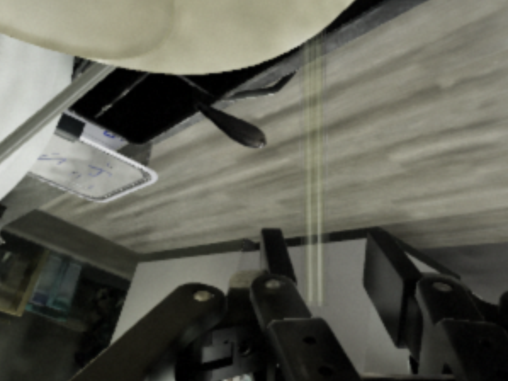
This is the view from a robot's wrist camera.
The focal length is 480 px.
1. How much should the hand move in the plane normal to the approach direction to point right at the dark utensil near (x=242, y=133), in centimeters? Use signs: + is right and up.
-2.7, 3.1
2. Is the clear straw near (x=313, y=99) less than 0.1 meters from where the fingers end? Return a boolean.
true
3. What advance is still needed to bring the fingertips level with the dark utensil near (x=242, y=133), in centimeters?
6.3
